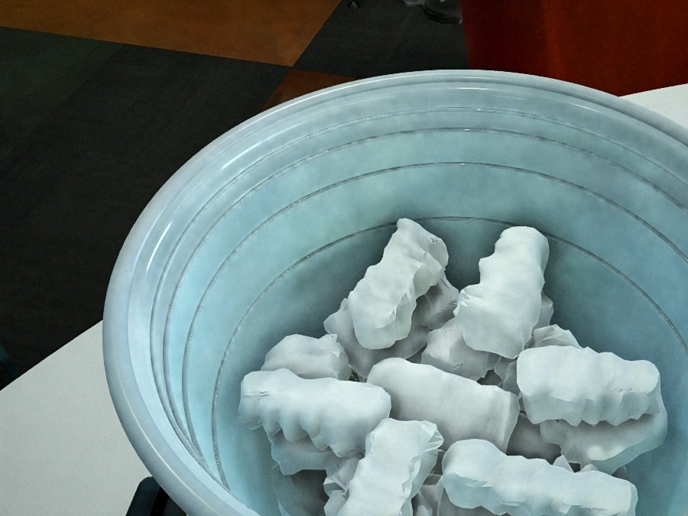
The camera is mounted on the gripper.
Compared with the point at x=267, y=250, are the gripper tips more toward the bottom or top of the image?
The gripper tips are closer to the bottom edge than the point at x=267, y=250.
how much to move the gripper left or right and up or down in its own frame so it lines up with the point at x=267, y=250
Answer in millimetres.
The gripper should go 29 mm to the left and 41 mm up.
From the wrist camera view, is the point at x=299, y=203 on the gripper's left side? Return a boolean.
true
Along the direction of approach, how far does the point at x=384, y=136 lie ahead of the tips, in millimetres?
The point at x=384, y=136: 20 mm.
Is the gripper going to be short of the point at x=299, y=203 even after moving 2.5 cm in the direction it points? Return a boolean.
false
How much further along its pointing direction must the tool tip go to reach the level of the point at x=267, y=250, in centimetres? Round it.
1 cm forward.
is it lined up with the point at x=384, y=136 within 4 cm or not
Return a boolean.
false
